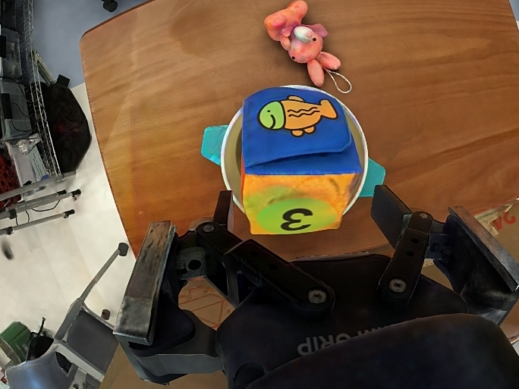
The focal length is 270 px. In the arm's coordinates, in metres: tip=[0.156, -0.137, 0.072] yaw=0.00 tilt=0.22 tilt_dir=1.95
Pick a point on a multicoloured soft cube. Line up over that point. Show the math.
Multicoloured soft cube: at (289, 132)
Where the gripper would land: (293, 163)
Error right in the image ≈ -0.008 m
Error up in the image ≈ 0.036 m
Image right, in the arm's axes = (cos(yaw), sin(yaw)) = (cos(0.00), sin(0.00)) = (1.000, 0.000)
Image up, in the arm's axes = (-sin(yaw), cos(yaw)) = (0.000, 1.000)
Move = error right × image right + error up × image up = -0.008 × (1.000, 0.000) + 0.036 × (0.000, 1.000) = (-0.008, 0.036) m
New position = tip + move = (0.156, -0.137) + (-0.008, 0.036) = (0.148, -0.101) m
Length of the move = √((-0.008)² + 0.036²) = 0.037 m
Lined up already (within 0.02 m)? 0.037 ≥ 0.02, so no
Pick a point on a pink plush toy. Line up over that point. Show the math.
Pink plush toy: at (292, 36)
Where the gripper would land: (293, 163)
Error right in the image ≈ 0.003 m
Error up in the image ≈ 0.125 m
Image right, in the arm's axes = (cos(yaw), sin(yaw)) = (cos(0.00), sin(0.00)) = (1.000, 0.000)
Image up, in the arm's axes = (-sin(yaw), cos(yaw)) = (0.000, 1.000)
Move = error right × image right + error up × image up = 0.003 × (1.000, 0.000) + 0.125 × (0.000, 1.000) = (0.003, 0.125) m
New position = tip + move = (0.156, -0.137) + (0.003, 0.125) = (0.159, -0.012) m
Length of the move = √(0.003² + 0.125²) = 0.125 m
Lined up already (within 0.02 m)? 0.125 ≥ 0.02, so no
